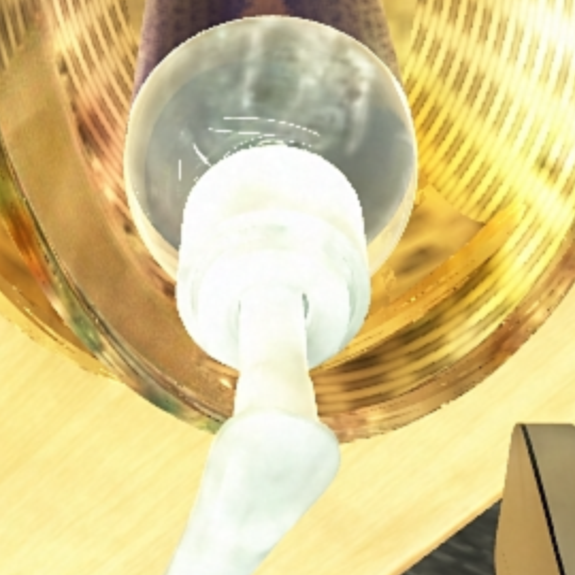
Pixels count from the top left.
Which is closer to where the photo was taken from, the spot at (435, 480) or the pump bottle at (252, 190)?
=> The pump bottle at (252, 190).
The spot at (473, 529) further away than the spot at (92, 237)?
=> Yes.
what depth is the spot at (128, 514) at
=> About 17.9 inches.
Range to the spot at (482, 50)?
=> About 13.4 inches.
